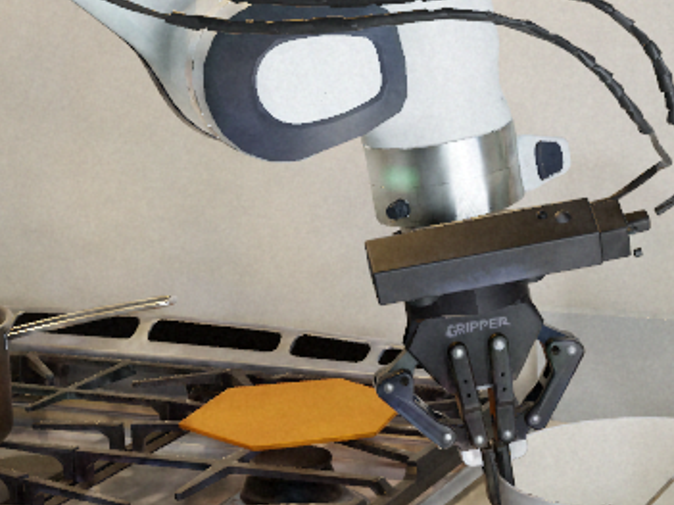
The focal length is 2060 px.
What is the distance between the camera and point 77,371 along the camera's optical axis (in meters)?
1.99

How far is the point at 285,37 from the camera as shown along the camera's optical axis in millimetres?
1111

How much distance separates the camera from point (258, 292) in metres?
1.97

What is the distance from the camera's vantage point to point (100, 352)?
1962 mm

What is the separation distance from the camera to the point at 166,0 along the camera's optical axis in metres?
1.22

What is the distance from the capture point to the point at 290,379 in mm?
1853

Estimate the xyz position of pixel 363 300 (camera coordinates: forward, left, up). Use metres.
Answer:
(1.922, -0.025, -0.045)

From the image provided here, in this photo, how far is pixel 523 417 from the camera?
1.23 metres

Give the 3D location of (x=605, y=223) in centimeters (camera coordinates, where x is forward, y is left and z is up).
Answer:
(112.1, -14.7, 1.6)

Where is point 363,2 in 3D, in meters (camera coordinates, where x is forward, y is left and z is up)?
(0.994, -0.013, 0.119)

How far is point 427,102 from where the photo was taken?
1.15m

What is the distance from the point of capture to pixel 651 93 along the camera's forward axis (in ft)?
5.77
